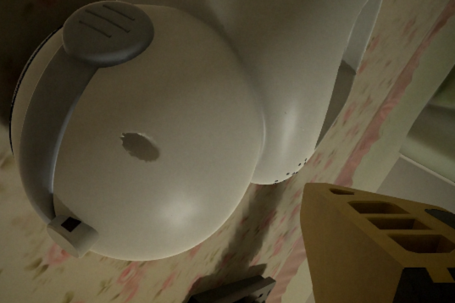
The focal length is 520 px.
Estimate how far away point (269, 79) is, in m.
0.17
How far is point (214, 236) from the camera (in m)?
0.47
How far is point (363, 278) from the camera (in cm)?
10.6
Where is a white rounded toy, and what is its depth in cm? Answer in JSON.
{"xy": [222, 93], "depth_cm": 16.0}
